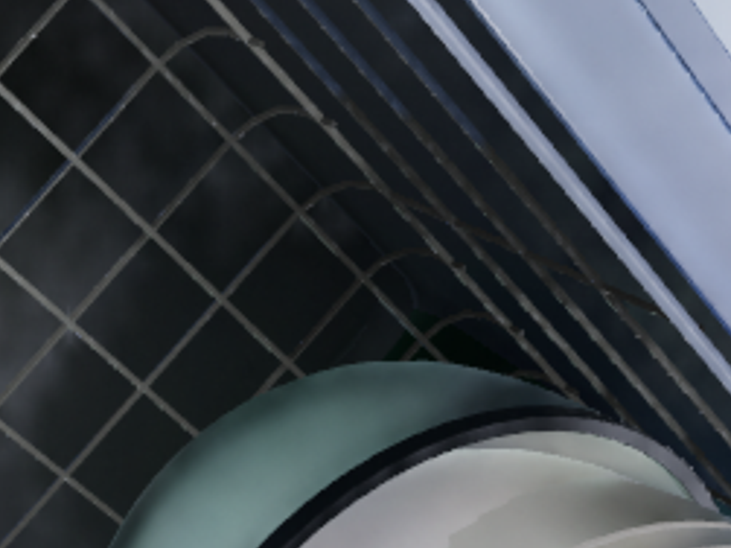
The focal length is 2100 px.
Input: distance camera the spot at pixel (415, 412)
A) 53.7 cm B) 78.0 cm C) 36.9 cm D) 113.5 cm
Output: C) 36.9 cm
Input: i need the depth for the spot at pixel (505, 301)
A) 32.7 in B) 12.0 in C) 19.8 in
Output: C) 19.8 in
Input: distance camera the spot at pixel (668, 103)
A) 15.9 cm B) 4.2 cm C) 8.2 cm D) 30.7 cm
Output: D) 30.7 cm
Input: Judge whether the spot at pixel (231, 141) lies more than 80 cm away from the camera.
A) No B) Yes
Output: A) No
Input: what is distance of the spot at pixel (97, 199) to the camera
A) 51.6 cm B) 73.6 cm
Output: A) 51.6 cm
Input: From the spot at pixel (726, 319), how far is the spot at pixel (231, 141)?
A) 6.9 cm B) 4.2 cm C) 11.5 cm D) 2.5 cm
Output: C) 11.5 cm
